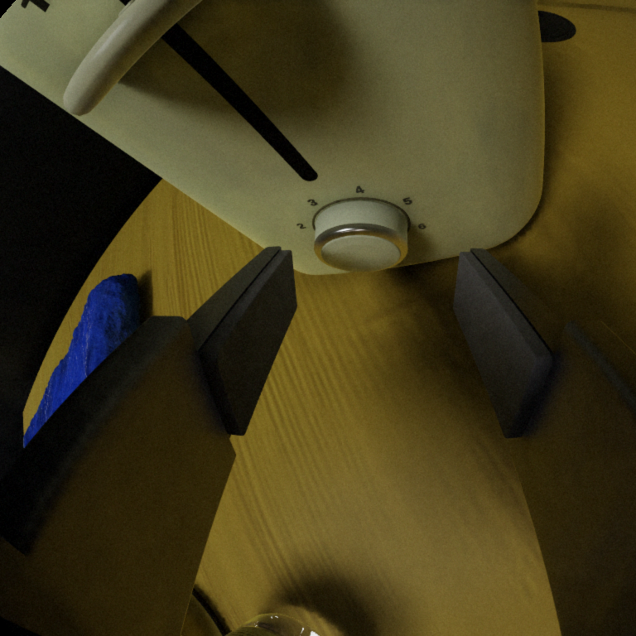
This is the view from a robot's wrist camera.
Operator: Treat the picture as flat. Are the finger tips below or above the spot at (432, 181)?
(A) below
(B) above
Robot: (A)
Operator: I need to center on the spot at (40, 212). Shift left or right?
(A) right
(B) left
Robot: (B)
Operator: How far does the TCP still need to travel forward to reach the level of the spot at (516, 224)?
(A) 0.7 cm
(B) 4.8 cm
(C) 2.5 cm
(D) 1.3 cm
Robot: (C)
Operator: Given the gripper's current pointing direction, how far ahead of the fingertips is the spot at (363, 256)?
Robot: 0.8 cm
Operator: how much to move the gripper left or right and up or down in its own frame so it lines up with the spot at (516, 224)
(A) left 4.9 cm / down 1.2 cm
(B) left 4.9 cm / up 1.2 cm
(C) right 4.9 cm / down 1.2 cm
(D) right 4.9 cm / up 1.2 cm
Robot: (D)
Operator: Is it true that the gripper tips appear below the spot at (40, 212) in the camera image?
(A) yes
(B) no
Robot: (A)
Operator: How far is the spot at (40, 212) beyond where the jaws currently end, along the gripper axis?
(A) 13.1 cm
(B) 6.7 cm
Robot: (A)
